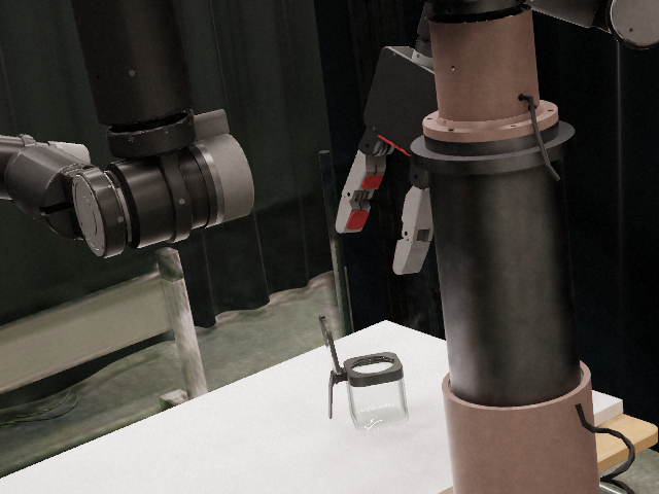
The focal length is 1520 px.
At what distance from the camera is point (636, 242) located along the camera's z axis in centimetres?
319.3

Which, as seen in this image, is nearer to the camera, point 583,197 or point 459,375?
point 459,375

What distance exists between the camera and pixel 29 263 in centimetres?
379.0

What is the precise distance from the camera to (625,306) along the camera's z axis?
3.27 metres

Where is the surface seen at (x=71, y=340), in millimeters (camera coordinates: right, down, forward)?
(-604, 218, 3549)

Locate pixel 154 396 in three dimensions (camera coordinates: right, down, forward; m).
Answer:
(-0.449, 0.385, 3.899)

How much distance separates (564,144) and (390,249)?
1750 mm

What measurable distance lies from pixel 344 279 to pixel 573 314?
2078 mm

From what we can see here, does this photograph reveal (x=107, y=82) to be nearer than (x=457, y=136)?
Yes

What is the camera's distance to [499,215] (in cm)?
147.4

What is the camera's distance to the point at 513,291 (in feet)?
4.92

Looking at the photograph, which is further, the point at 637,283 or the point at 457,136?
the point at 637,283

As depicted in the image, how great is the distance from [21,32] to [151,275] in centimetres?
69.0

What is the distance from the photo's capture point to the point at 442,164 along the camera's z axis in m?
1.47

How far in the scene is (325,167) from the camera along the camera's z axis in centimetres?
353.2

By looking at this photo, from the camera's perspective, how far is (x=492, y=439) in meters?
1.54

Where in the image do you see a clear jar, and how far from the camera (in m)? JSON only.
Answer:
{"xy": [371, 372], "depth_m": 2.048}

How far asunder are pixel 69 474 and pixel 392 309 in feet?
4.57
